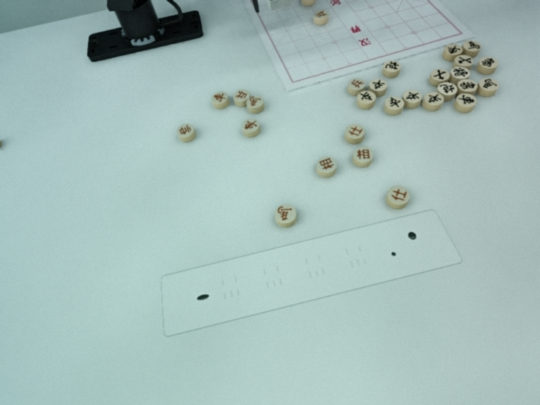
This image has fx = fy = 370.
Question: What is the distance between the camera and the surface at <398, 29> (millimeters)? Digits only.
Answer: 582

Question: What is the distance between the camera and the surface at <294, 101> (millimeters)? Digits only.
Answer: 525

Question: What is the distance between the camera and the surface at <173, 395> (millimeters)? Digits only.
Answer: 339

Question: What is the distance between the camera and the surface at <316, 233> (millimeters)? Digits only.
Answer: 411

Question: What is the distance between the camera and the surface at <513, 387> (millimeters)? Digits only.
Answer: 314

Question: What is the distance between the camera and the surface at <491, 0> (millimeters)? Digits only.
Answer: 601

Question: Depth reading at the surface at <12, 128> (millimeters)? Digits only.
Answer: 559

